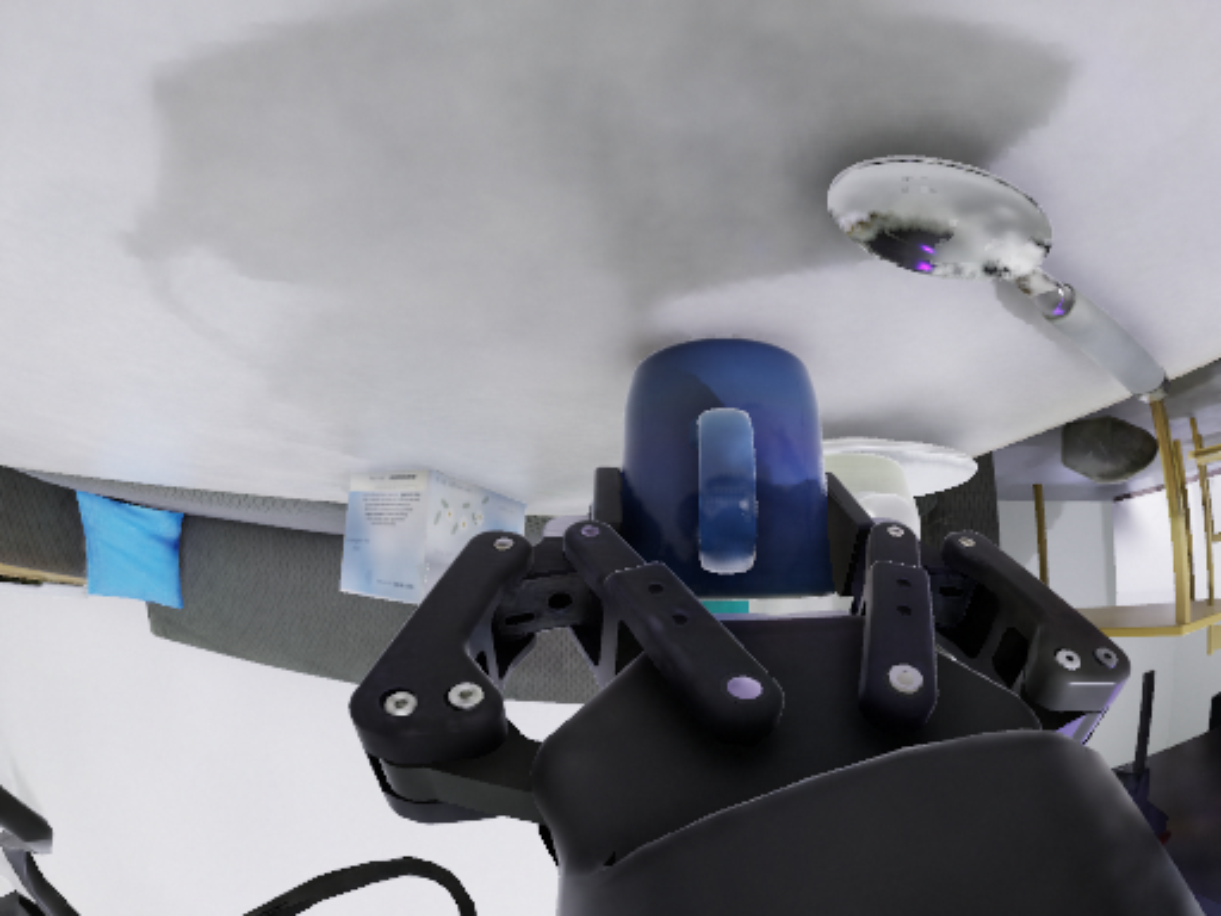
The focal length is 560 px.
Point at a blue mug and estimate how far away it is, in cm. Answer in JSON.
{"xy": [688, 487], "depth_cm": 13.1}
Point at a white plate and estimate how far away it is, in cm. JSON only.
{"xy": [945, 468], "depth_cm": 24.1}
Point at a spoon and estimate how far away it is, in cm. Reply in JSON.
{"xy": [1000, 234], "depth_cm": 8.3}
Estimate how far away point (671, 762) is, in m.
0.07
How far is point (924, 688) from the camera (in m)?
0.07
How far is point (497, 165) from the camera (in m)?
0.08
